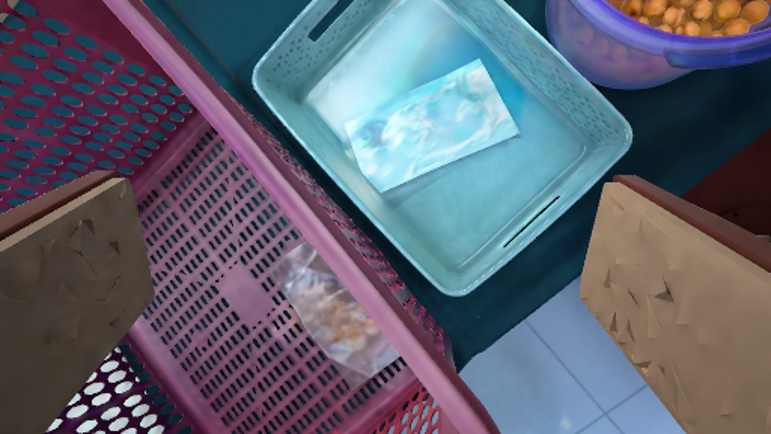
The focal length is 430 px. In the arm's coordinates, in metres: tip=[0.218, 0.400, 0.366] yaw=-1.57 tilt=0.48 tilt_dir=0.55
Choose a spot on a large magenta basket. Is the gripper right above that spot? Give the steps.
Large magenta basket: pixel (288, 192)
Where the gripper would land: (468, 221)
Gap right in the picture ≈ -0.084 m
Gap up in the picture ≈ 0.017 m
Picture right, in the arm's axes = (cos(yaw), sin(yaw)) = (cos(-1.57), sin(-1.57)) = (0.001, -1.000)
Picture up, in the arm's axes = (-sin(yaw), cos(yaw)) = (1.000, 0.001)
Move = gap right * picture right + gap up * picture up = -0.084 * (0.001, -1.000) + 0.017 * (1.000, 0.001) = (0.017, 0.084) m
Goal = tip + move = (0.218, 0.400) + (0.017, 0.084) = (0.235, 0.484) m
Distance to move = sqrt(0.017^2 + 0.084^2) = 0.086 m
Lined up (within 0.02 m)? 0.086 >= 0.02, so no
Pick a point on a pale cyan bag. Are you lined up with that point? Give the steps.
Pale cyan bag: pixel (454, 109)
Where the gripper would land: (468, 221)
Gap right in the picture ≈ -0.016 m
Gap up in the picture ≈ 0.125 m
Picture right, in the arm's axes = (cos(yaw), sin(yaw)) = (cos(-1.57), sin(-1.57)) = (0.001, -1.000)
Picture up, in the arm's axes = (-sin(yaw), cos(yaw)) = (1.000, 0.001)
Move = gap right * picture right + gap up * picture up = -0.016 * (0.001, -1.000) + 0.125 * (1.000, 0.001) = (0.125, 0.016) m
Goal = tip + move = (0.218, 0.400) + (0.125, 0.016) = (0.343, 0.416) m
Distance to move = sqrt(0.125^2 + 0.016^2) = 0.126 m
Lined up (within 0.02 m)? 0.126 >= 0.02, so no
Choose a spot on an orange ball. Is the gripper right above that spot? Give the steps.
Orange ball: pixel (756, 11)
Where the gripper would land: (468, 221)
Gap right in the picture ≈ 0.225 m
Gap up in the picture ≈ 0.168 m
Picture right, in the arm's axes = (cos(yaw), sin(yaw)) = (cos(-1.57), sin(-1.57)) = (0.001, -1.000)
Picture up, in the arm's axes = (-sin(yaw), cos(yaw)) = (1.000, 0.001)
Move = gap right * picture right + gap up * picture up = 0.225 * (0.001, -1.000) + 0.168 * (1.000, 0.001) = (0.168, -0.225) m
Goal = tip + move = (0.218, 0.400) + (0.168, -0.225) = (0.386, 0.175) m
Distance to move = sqrt(0.168^2 + (-0.225)^2) = 0.281 m
Lined up (within 0.02 m)? 0.281 >= 0.02, so no
